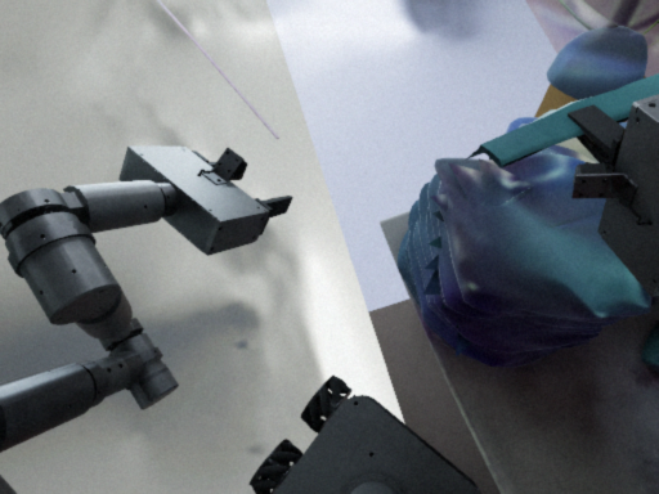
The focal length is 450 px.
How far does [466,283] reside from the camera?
0.58 metres

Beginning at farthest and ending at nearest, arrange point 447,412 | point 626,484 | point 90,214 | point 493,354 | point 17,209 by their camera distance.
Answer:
point 447,412, point 626,484, point 493,354, point 90,214, point 17,209

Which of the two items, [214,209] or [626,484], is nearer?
[214,209]

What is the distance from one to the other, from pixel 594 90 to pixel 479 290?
82.8cm

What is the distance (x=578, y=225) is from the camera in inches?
23.81

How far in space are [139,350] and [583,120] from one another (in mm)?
627

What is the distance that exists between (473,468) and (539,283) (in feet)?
3.72

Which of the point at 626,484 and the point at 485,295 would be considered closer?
the point at 485,295

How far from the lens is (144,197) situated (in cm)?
42.7

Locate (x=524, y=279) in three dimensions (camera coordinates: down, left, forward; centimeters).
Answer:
(4.2, -24.9, 57.1)

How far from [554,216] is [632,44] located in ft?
2.23

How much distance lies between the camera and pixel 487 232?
0.60 metres

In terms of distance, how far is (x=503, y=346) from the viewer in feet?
2.12

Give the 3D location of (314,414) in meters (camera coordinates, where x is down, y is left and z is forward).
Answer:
(0.528, 0.046, 1.404)

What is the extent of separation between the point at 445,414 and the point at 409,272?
0.88 metres

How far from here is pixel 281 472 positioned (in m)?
1.37

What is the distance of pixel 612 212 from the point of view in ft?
1.34

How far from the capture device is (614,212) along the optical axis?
0.41 m

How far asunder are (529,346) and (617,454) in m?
0.33

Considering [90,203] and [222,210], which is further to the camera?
[222,210]

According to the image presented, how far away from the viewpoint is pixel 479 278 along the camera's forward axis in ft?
1.90

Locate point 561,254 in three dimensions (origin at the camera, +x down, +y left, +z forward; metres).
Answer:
(0.009, -0.304, 0.586)

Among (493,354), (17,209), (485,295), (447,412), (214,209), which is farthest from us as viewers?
(447,412)
